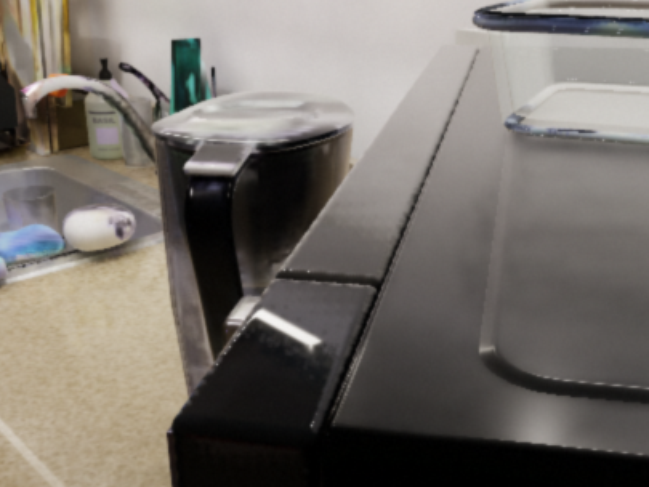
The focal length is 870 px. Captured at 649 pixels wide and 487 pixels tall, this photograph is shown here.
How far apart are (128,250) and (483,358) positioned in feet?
3.118

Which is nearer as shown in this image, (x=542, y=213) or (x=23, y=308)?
(x=542, y=213)

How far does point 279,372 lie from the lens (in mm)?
184

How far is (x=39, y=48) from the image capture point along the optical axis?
4.810 ft

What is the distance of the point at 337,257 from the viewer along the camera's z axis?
0.246m

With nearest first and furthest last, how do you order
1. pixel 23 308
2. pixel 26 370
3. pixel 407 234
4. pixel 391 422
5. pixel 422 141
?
pixel 391 422 < pixel 407 234 < pixel 422 141 < pixel 26 370 < pixel 23 308

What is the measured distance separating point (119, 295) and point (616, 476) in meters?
0.860

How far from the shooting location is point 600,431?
15.9 centimetres

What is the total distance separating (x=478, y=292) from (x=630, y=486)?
7.8 centimetres

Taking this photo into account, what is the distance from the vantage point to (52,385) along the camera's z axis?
777 millimetres

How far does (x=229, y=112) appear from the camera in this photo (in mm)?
630

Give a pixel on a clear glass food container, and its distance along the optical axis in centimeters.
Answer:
(596,47), 33.5 centimeters

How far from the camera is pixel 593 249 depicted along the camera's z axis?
0.243 m

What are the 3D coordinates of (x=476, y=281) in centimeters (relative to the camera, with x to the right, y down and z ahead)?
(4.0, 1.0, 22.7)

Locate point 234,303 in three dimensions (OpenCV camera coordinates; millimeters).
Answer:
(-55, 37, 528)

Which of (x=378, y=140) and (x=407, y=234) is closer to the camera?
(x=407, y=234)

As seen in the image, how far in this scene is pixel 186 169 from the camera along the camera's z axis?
1.648 feet

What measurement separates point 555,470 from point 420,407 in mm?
29
